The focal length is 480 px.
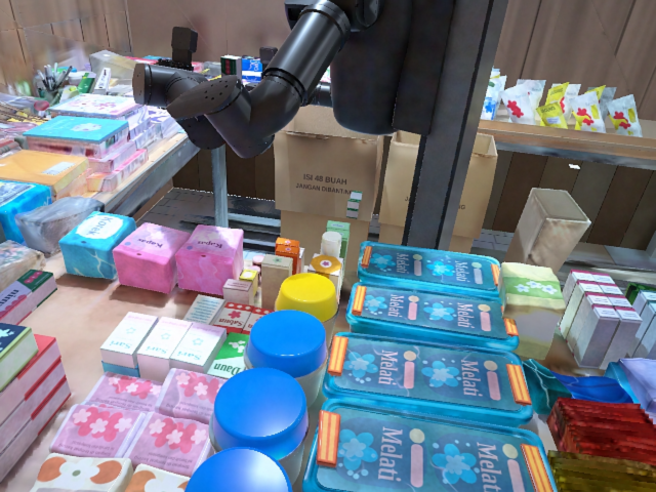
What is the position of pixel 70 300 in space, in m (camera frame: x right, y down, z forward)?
(-0.449, 0.096, 0.830)

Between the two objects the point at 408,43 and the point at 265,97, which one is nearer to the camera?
the point at 265,97

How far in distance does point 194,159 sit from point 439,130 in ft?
7.337

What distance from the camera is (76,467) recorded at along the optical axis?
1.705 ft

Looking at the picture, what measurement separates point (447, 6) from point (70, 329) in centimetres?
88.5

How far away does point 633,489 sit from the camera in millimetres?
536

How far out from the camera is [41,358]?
584 mm

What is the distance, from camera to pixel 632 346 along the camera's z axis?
799mm

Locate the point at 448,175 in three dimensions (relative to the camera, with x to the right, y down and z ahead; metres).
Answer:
(0.269, -0.157, 1.064)

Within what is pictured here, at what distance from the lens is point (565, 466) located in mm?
555

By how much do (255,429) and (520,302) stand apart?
0.457 m

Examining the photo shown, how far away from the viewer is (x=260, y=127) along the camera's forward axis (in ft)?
2.456

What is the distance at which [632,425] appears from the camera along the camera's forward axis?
61.9 centimetres

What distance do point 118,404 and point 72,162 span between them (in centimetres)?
74.6

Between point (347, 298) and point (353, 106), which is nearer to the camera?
point (347, 298)

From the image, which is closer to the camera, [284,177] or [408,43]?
[408,43]

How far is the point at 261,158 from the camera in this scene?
2895 millimetres

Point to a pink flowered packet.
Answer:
(87, 437)
